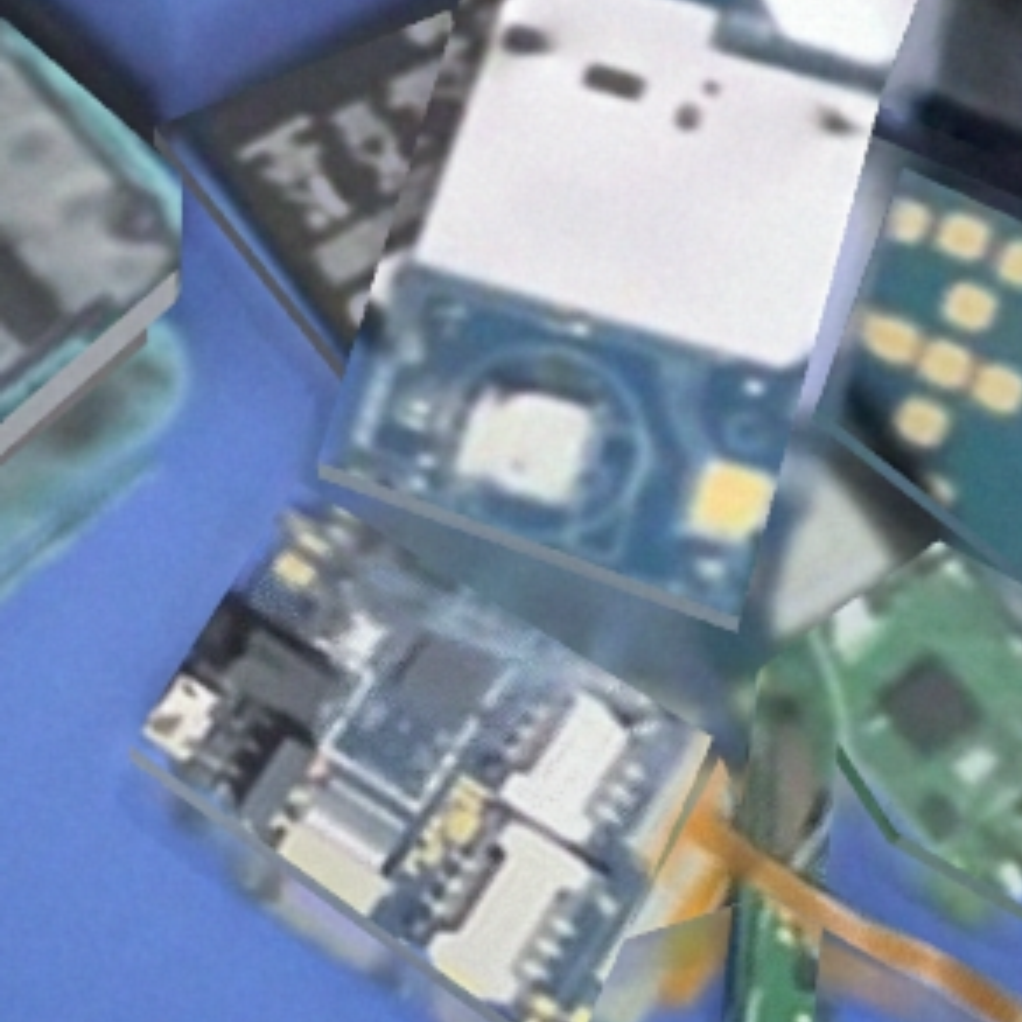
| gripper opening for the small circuit board at column 523, row 764 | 33mm. |
| the small circuit board at column 523, row 764 depth estimate | 320mm. |
| the small circuit board at column 523, row 764 maximum length | 48mm. |
